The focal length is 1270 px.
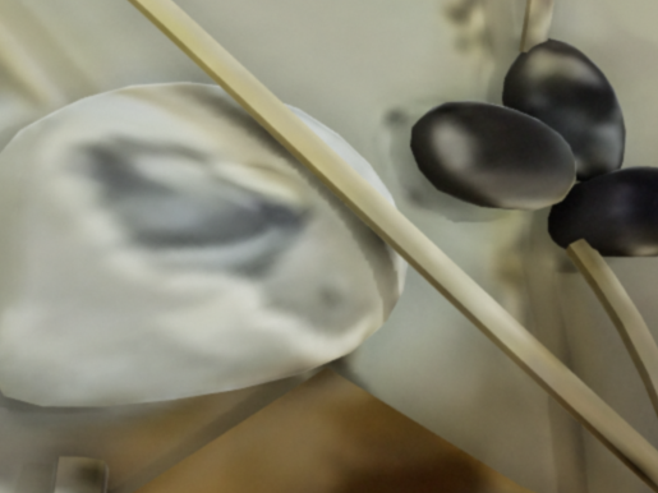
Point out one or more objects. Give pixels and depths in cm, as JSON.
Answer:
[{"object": "thin wooden stick", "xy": [463, 289], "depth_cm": 22.8}, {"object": "thin curved beige strip", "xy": [652, 358], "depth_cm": 25.1}]

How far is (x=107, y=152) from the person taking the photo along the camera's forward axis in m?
0.234

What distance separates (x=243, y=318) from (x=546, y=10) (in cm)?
10.2

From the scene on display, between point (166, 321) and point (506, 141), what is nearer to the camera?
point (166, 321)

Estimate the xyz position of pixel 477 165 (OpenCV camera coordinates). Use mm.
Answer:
(30, -17, 261)

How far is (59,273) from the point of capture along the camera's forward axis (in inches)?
9.16

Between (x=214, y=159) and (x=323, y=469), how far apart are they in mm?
62

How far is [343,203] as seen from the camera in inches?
9.31

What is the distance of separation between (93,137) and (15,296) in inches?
1.30

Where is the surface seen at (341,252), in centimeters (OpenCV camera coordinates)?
(0.2, 0.1, 23.3)

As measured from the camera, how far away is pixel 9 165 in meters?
0.239

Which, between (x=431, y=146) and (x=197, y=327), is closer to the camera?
(x=197, y=327)

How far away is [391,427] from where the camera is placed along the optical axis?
0.802 ft

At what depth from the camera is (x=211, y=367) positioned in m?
0.235

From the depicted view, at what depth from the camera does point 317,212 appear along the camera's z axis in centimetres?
23.4

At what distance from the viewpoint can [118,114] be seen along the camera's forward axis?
24.0 centimetres

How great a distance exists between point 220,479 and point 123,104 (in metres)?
0.074
